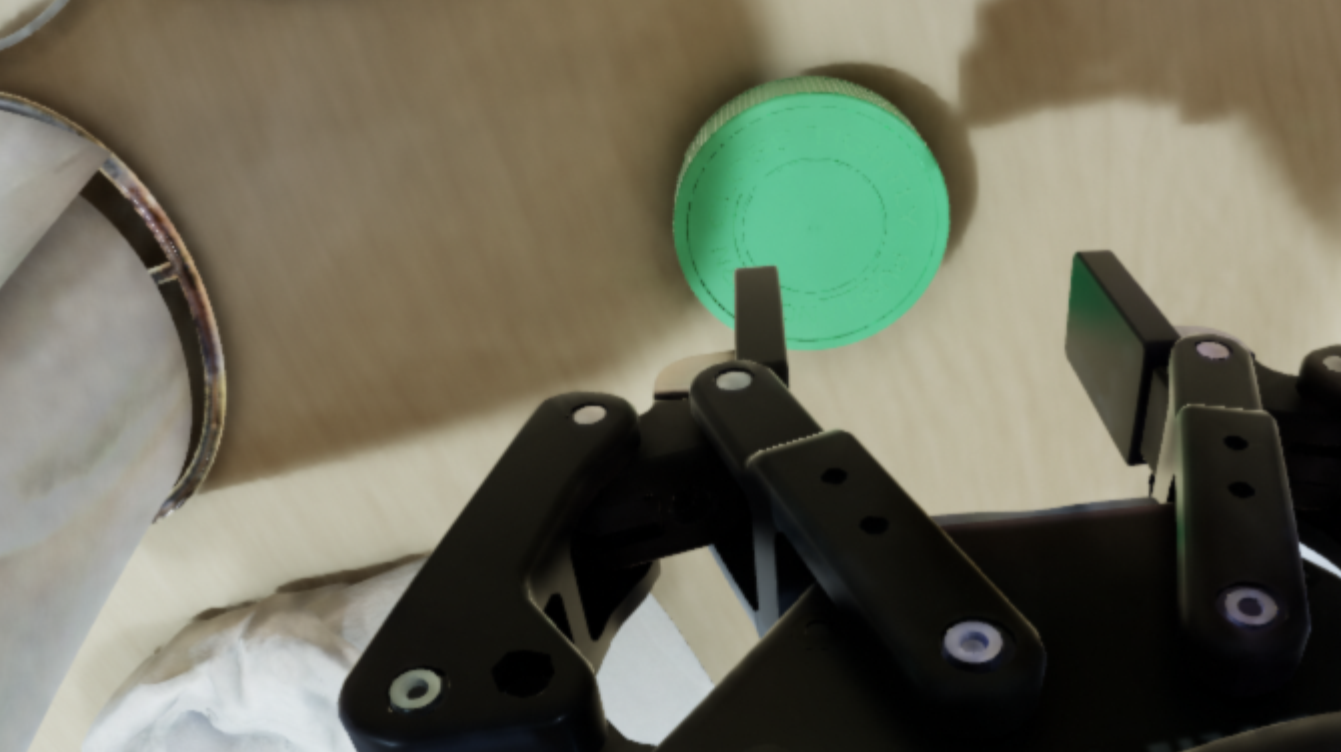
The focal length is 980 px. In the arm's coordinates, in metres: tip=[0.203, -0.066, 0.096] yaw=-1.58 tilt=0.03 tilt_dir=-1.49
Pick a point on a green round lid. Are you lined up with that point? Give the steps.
Green round lid: at (841, 235)
Where the gripper would land: (866, 179)
Offset right in the picture ~ -0.007 m
Offset up in the picture ~ -0.014 m
Picture right, in the arm's axes = (cos(yaw), sin(yaw)) = (cos(-1.58), sin(-1.58)) = (-0.009, -1.000)
Picture up, in the arm's axes = (-sin(yaw), cos(yaw)) = (1.000, -0.009)
Move = offset right * picture right + offset up * picture up = -0.007 * (-0.009, -1.000) + (-0.014) * (1.000, -0.009) = (-0.014, 0.007) m
Goal = tip + move = (0.203, -0.066) + (-0.014, 0.007) = (0.189, -0.059) m
Distance to move = sqrt((-0.014)**2 + 0.007**2) = 0.016 m
Lined up (within 0.02 m)? 0.016 < 0.02, so yes
